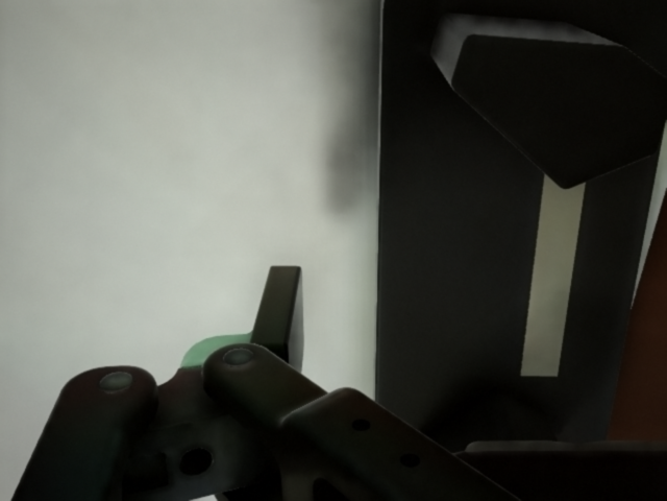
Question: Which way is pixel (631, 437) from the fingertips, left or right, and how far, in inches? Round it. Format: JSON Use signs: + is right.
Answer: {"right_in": 2}

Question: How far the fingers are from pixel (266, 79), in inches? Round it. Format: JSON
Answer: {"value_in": 3}

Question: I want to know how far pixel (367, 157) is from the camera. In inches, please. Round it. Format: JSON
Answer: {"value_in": 7}

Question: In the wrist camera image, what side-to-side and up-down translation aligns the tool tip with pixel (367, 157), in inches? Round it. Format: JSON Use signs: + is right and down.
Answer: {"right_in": -1, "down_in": -1}

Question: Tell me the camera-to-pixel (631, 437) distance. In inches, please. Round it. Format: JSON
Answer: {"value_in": 8}

